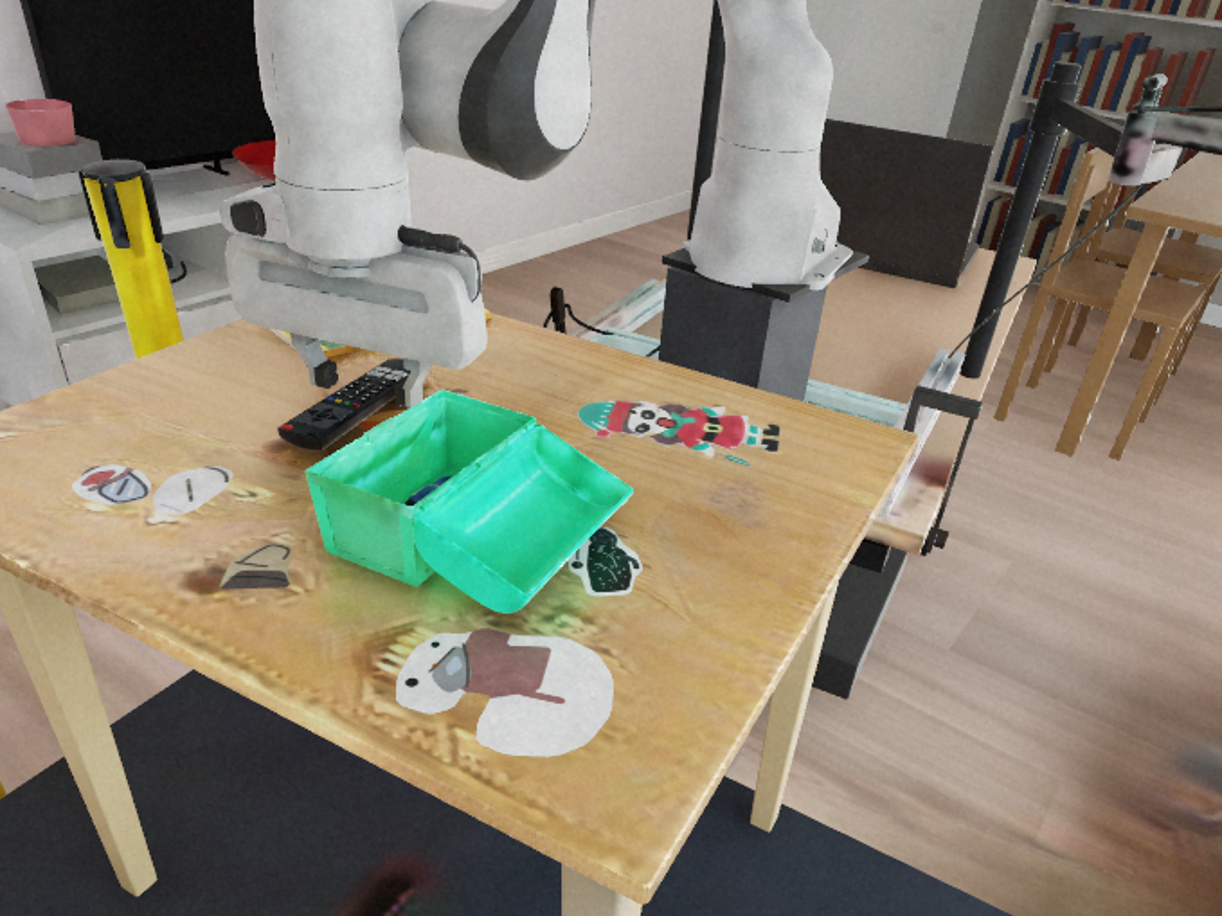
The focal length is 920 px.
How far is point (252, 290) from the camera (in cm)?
69.0
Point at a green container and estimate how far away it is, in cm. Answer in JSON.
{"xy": [521, 526], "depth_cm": 57.6}
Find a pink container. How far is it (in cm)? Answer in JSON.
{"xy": [26, 119], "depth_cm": 209.6}
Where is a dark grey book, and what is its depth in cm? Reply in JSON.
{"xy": [29, 161], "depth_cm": 210.0}
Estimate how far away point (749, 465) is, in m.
0.699
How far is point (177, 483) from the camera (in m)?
0.626
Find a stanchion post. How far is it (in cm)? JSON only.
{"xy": [134, 258], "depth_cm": 114.1}
